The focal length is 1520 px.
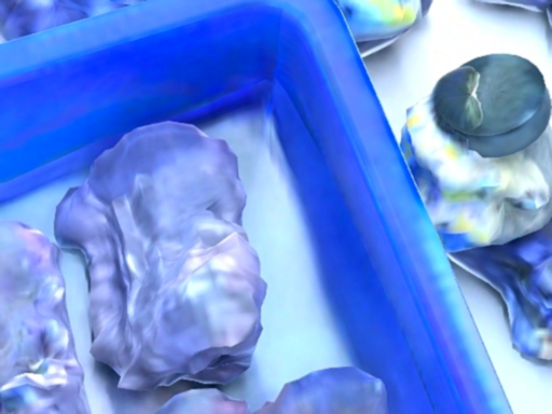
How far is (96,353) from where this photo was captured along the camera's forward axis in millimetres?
405

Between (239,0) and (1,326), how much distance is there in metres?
0.11

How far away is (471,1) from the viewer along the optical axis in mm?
468

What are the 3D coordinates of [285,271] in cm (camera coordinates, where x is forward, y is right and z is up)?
(42.6, 0.3, -1.8)

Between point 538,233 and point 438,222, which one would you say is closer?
point 438,222

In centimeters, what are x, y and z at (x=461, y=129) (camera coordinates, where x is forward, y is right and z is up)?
(38.2, 4.7, 1.9)

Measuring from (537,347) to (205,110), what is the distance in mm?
114

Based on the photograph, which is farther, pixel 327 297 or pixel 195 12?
pixel 327 297

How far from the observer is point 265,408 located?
14.99 inches

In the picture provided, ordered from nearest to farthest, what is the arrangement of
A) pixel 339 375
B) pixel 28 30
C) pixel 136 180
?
pixel 339 375 < pixel 136 180 < pixel 28 30

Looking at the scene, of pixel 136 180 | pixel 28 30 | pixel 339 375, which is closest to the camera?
pixel 339 375

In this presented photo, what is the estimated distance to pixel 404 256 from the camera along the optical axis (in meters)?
0.37

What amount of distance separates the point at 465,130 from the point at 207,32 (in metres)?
0.07

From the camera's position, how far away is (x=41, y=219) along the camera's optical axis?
1.402ft

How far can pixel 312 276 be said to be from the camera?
1.389 feet

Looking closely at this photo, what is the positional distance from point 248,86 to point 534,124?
0.09 metres

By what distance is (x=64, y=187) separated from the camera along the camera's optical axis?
16.85 inches

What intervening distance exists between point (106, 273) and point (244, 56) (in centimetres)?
7.0

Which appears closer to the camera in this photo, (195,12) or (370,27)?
(195,12)

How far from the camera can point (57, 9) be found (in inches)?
17.12

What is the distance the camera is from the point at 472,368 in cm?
35.7

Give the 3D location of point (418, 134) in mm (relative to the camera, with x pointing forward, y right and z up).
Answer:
(392, 37, 19)

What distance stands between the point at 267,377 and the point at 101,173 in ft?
0.24
